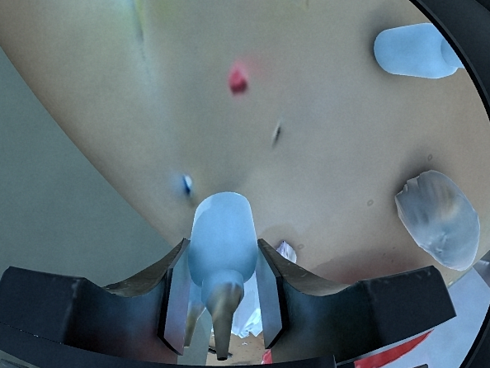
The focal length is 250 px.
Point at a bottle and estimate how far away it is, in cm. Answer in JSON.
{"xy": [216, 271], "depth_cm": 11.2}
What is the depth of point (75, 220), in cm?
16.1
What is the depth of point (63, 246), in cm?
14.2
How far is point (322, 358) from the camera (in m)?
0.026
